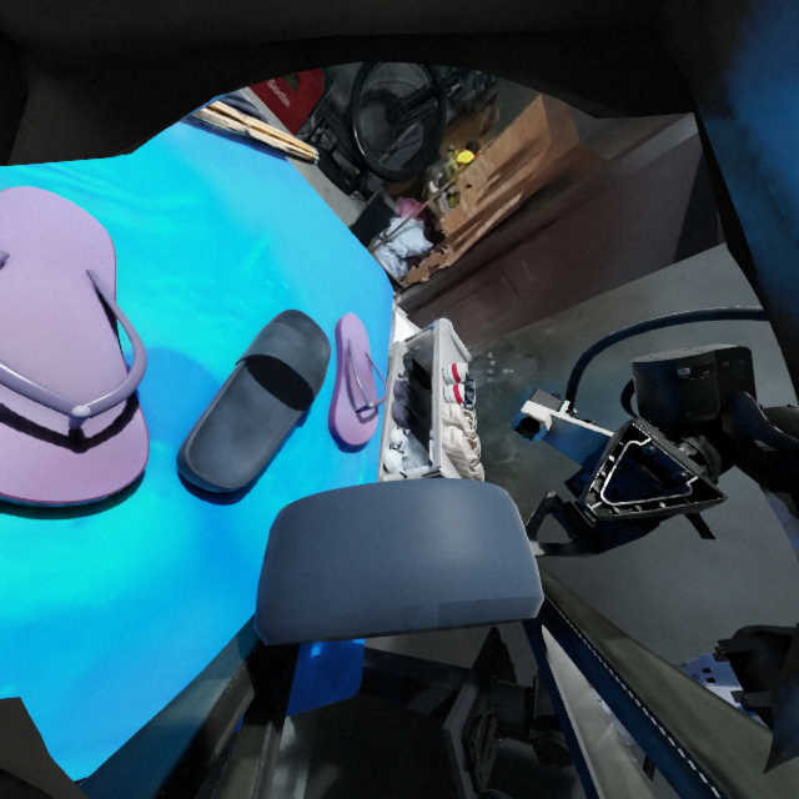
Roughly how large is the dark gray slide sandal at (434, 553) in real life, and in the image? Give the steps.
Actual size ≈ 5.7 cm
Edges: (260, 571), (530, 544)
Size in pixels = √((530 − 260)² + (571 − 544)²) = 271 px
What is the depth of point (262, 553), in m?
0.279
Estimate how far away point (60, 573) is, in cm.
18.2
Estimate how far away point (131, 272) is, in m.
0.273
